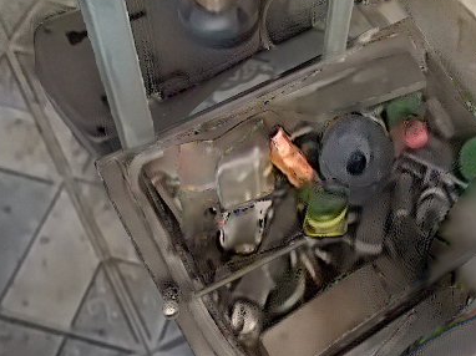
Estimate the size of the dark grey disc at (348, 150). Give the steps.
Actual span: about 6.9 cm
Edge pixels: (321, 150), (393, 150)
Apparent span = 393 - 321 = 72 px
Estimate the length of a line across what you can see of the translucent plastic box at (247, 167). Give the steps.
Actual span: about 5.3 cm
Edge pixels: (214, 175), (271, 163)
Apparent span = sqrt((271 - 214)^2 + (175 - 163)^2) = 58 px
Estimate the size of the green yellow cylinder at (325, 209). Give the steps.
Actual span: about 5.2 cm
Edge pixels: (323, 240), (328, 184)
Apparent span = sqrt((328 - 323)^2 + (240 - 184)^2) = 56 px
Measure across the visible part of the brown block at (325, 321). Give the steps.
Actual span: about 4.1 cm
Edge pixels: (311, 298), (338, 342)
Apparent span = sqrt((338 - 311)^2 + (342 - 298)^2) = 52 px
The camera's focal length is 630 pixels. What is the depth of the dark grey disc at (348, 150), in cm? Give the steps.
Distance = focal length * actual span / apparent span = 630 * 6.9 / 72 = 60.4 cm
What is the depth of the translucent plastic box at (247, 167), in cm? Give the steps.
Distance = focal length * actual span / apparent span = 630 * 5.3 / 58 = 57.6 cm
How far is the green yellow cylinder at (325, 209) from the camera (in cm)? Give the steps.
Distance = focal length * actual span / apparent span = 630 * 5.2 / 56 = 58.5 cm
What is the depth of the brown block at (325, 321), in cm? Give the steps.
Distance = focal length * actual span / apparent span = 630 * 4.1 / 52 = 49.7 cm
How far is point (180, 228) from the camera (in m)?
0.57
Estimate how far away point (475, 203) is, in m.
0.61
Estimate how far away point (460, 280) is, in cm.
54.6
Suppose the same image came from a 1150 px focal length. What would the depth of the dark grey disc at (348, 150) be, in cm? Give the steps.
Distance = focal length * actual span / apparent span = 1150 * 6.9 / 72 = 110.2 cm
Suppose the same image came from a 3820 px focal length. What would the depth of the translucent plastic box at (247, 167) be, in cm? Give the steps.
Distance = focal length * actual span / apparent span = 3820 * 5.3 / 58 = 349.1 cm
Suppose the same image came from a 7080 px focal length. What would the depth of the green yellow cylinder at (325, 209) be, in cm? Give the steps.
Distance = focal length * actual span / apparent span = 7080 * 5.2 / 56 = 657.4 cm
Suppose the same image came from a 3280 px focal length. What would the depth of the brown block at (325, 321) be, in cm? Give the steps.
Distance = focal length * actual span / apparent span = 3280 * 4.1 / 52 = 258.6 cm
